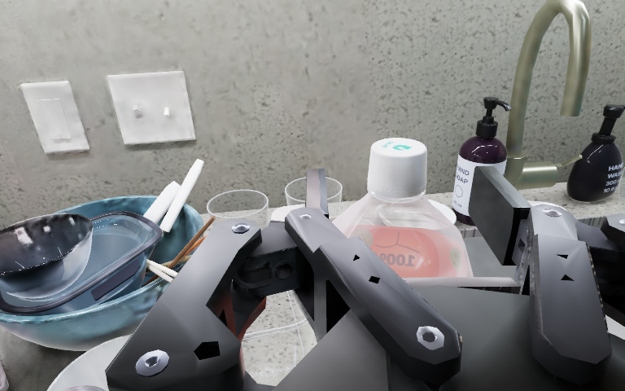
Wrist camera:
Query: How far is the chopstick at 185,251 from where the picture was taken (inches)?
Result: Its depth is about 17.3 in.
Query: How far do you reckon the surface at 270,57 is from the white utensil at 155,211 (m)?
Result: 0.304 m
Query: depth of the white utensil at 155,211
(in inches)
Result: Roughly 23.4 in.
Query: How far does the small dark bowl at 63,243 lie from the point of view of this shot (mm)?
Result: 508 mm or so.
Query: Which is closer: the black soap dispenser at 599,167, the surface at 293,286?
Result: The surface at 293,286 is closer.
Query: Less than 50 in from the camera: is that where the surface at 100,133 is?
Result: Yes
